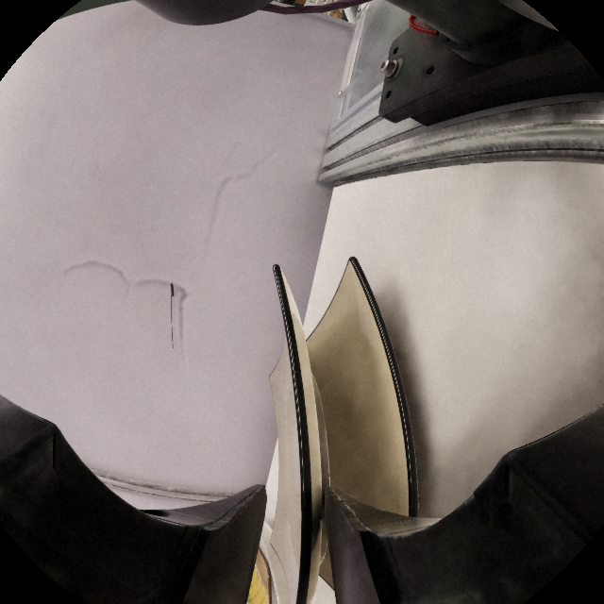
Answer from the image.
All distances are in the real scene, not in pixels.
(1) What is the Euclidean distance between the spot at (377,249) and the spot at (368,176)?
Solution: Best guess: 11.2 centimeters.
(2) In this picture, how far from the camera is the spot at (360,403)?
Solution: 14.4 centimeters or so.
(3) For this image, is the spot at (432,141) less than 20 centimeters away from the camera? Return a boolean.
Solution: True
